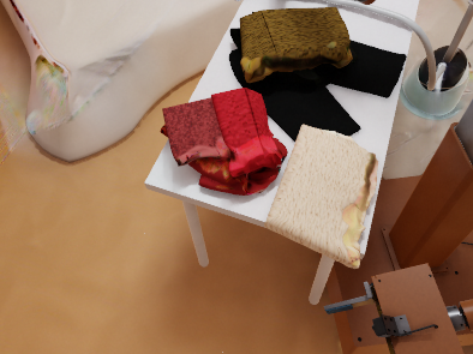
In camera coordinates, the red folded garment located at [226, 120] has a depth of 1.23 meters.
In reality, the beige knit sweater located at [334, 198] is 0.22 meters wide.
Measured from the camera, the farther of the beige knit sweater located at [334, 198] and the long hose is the long hose.
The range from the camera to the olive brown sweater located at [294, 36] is 1.37 meters.
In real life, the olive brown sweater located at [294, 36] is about 0.33 meters long.
